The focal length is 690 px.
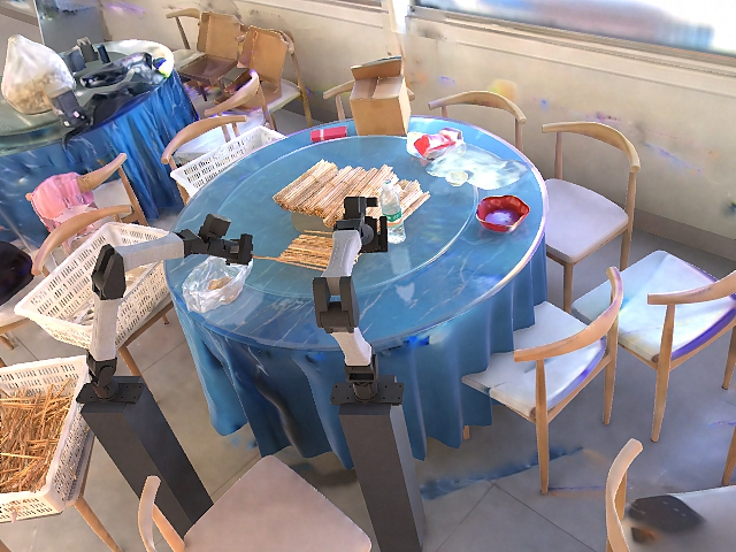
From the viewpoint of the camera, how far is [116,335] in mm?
2655

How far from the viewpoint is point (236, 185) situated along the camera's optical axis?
2.842 meters

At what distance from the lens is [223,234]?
6.705 ft

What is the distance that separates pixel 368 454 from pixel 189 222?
4.042ft

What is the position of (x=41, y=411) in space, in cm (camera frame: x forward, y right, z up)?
(236.9, -111.2, -46.1)

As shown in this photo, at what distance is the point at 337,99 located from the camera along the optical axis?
3547mm

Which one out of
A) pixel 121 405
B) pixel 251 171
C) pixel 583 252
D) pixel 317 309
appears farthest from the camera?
pixel 251 171

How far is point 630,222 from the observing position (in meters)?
2.804

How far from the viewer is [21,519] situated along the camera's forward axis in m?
2.164

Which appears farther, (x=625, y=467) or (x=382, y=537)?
(x=382, y=537)

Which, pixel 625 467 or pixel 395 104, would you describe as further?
pixel 395 104

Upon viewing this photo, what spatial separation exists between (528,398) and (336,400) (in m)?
0.663

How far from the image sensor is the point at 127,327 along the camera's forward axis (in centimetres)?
275.3

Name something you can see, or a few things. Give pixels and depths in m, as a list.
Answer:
- red bowl (504,221): 2.360 m
- translucent plastic sheet (455,160): 2.630 m
- chair (550,369): 2.259 m
- brown cardboard box (388,112): 2.844 m

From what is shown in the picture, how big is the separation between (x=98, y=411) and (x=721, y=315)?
6.552 ft

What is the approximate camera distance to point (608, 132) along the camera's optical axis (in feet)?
9.053

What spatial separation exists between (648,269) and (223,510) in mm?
1684

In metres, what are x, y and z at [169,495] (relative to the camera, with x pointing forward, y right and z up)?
(2.276, -0.650, -0.717)
